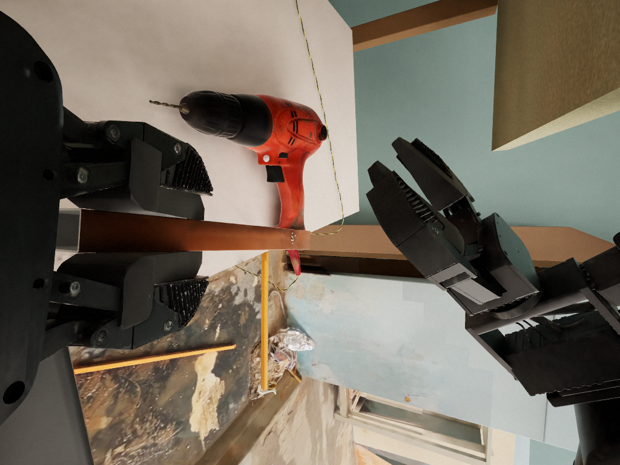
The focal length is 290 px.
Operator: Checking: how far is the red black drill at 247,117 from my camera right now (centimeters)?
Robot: Approx. 30.7 centimeters
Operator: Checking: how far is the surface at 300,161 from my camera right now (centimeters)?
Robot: Approx. 42.2 centimeters
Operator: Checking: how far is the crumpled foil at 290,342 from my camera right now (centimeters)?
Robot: Approx. 139.3 centimeters
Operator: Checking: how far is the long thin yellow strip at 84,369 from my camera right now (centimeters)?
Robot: Approx. 69.2 centimeters
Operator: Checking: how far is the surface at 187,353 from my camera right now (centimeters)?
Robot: Approx. 95.9 centimeters
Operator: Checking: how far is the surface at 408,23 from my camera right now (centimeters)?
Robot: Approx. 95.9 centimeters
